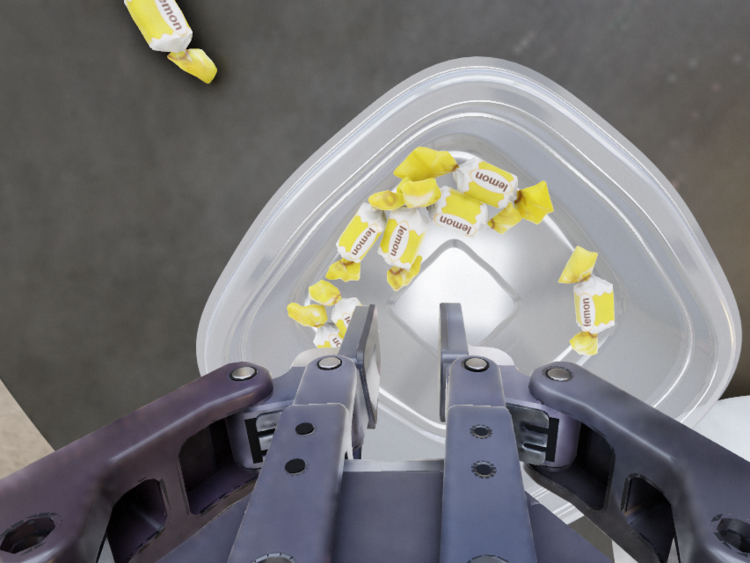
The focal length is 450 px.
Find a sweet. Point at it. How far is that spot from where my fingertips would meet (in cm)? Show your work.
Where the fingertips would meet: pixel (407, 331), depth ≈ 15.3 cm
Sweet: pixel (408, 218), depth ≈ 18.2 cm
Ahead = object depth - fingertip depth = 18.2 - 15.3 = 2.9 cm
Right of the fingertips ≈ 0.0 cm
Down from the fingertips ≈ -4.2 cm
Total distance = √(ahead² + right² + down²) = √(2.9² + 0.0² + (-4.2)²) = 5.1 cm
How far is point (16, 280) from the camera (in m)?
0.207
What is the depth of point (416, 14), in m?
0.173
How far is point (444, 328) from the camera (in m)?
0.129
